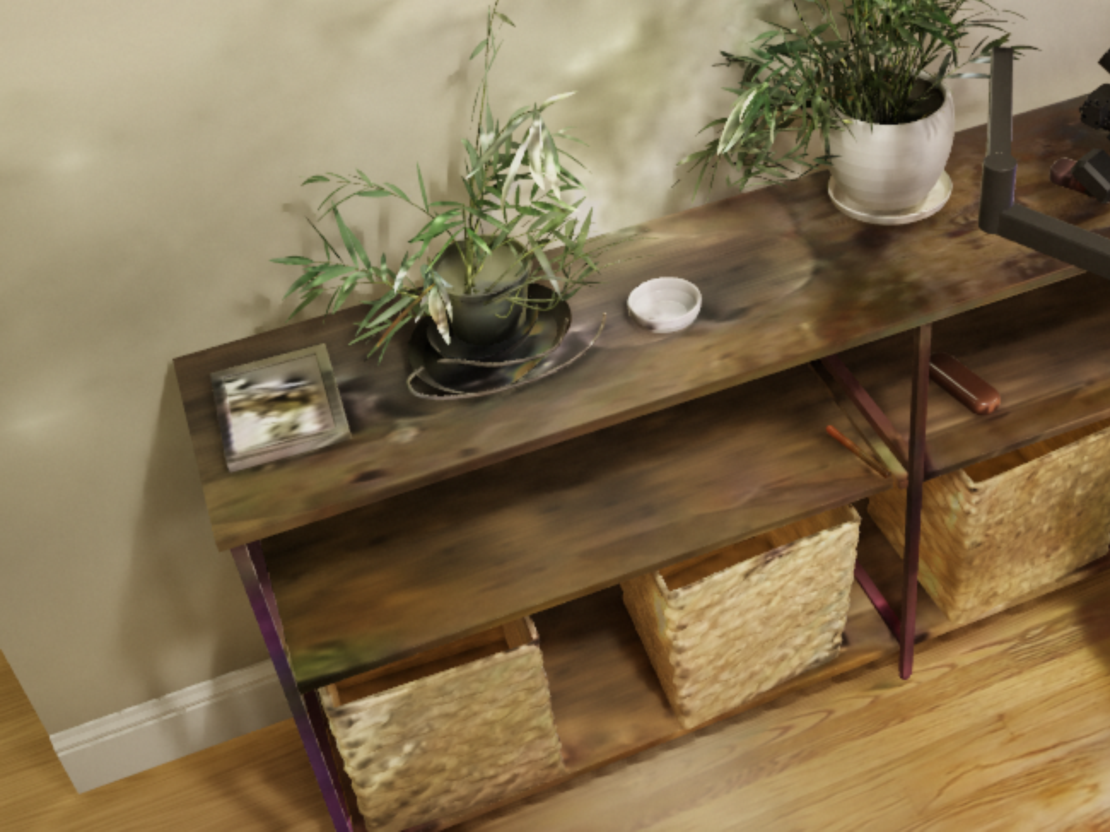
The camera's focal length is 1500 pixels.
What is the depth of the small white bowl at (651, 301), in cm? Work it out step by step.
Physical size ≈ 9.1 cm
Opposite edges: (628, 304), (699, 304)
Size in pixels = 699 - 628 = 71 px
Depth = focal length × physical size / size in pixels = 1500 × 9.1 / 71 = 192.3 cm
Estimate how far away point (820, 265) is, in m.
1.980
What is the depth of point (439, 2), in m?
1.806
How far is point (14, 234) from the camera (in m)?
1.772
